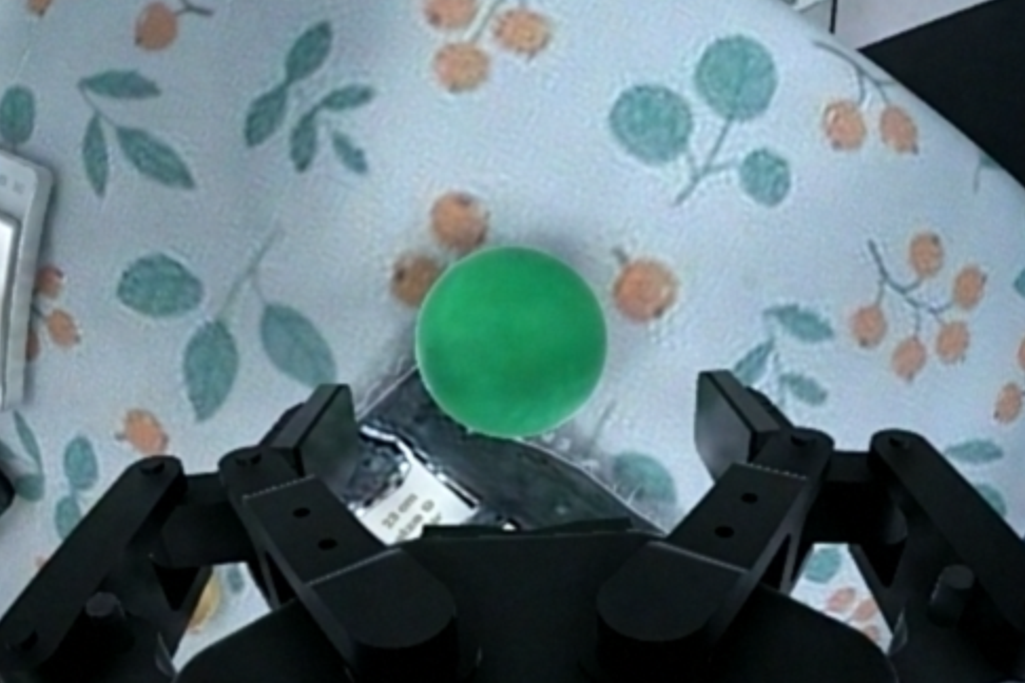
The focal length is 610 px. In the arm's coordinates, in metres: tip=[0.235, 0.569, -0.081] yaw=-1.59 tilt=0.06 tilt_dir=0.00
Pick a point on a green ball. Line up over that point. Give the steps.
Green ball: pixel (513, 365)
Where the gripper would land: (524, 387)
Offset right in the picture ~ -0.003 m
Offset up in the picture ~ 0.007 m
Picture right, in the arm's axes = (cos(yaw), sin(yaw)) = (cos(-1.59), sin(-1.59)) = (-0.019, -1.000)
Picture up, in the arm's axes = (-sin(yaw), cos(yaw)) = (1.000, -0.019)
Move = offset right * picture right + offset up * picture up = -0.003 * (-0.019, -1.000) + 0.007 * (1.000, -0.019) = (0.007, 0.003) m
New position = tip + move = (0.235, 0.569) + (0.007, 0.003) = (0.242, 0.572) m
Length of the move = sqrt(0.007**2 + 0.003**2) = 0.008 m
Lined up before moving (within 0.02 m)? 0.008 < 0.02, so yes
